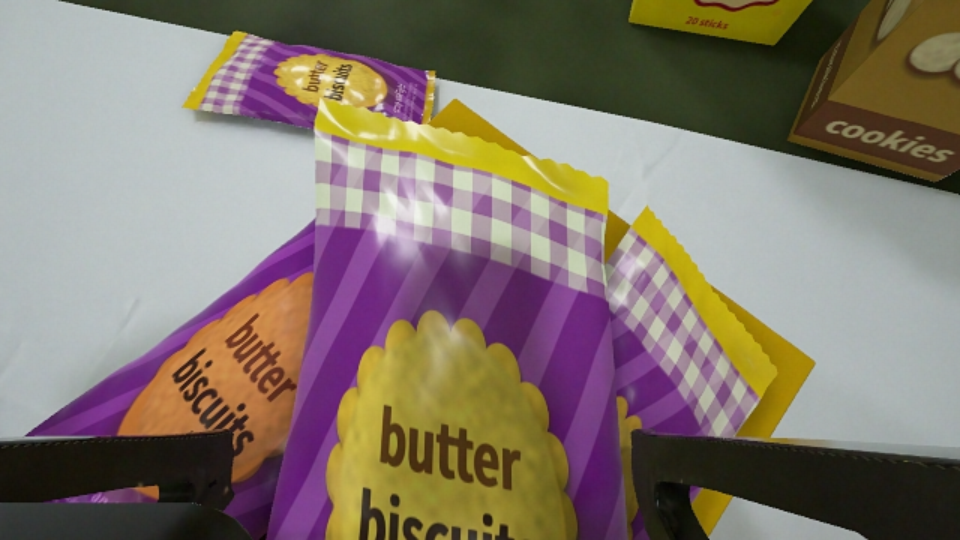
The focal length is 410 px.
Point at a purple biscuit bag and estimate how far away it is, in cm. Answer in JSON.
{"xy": [423, 356], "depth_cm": 10.0}
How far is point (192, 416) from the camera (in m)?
0.113
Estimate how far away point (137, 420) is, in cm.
11.7
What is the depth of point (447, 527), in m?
0.089
